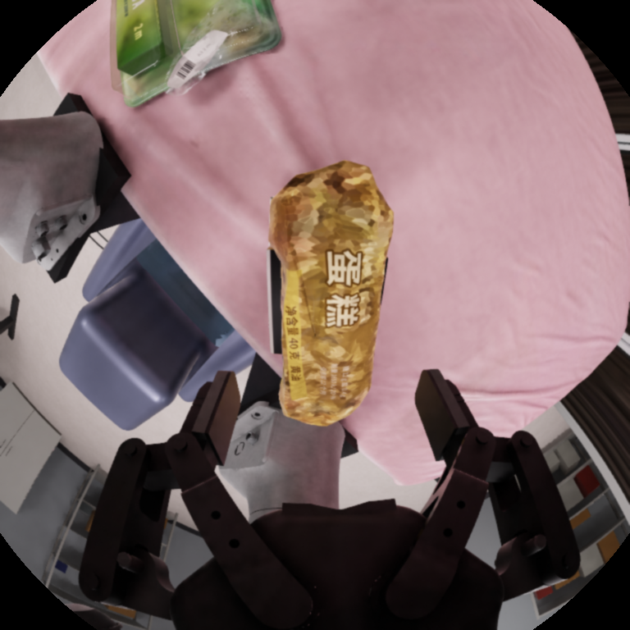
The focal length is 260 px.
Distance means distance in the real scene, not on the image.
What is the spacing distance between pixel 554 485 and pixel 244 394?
435 mm

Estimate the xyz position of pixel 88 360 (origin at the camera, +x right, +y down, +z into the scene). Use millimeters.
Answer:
(-354, 71, 301)

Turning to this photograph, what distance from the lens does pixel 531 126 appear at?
0.605 feet

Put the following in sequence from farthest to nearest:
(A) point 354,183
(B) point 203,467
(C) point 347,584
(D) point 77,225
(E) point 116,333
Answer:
(E) point 116,333 → (D) point 77,225 → (A) point 354,183 → (B) point 203,467 → (C) point 347,584

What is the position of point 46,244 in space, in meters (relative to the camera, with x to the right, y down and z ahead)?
(-0.311, -0.082, 0.183)

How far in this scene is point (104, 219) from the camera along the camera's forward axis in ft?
0.91

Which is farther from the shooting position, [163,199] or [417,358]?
[417,358]

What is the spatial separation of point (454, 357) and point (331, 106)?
34.3 cm

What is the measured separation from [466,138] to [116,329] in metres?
0.51

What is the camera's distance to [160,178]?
0.733ft

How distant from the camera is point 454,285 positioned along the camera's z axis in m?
0.28

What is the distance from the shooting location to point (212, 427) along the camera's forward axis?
81mm

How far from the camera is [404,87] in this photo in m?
0.18

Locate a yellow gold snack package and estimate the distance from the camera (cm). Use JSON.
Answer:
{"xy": [326, 382], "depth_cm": 18.3}

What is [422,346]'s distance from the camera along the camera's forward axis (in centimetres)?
32.3

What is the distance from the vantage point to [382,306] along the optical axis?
0.30 m

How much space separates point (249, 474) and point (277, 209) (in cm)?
30.0
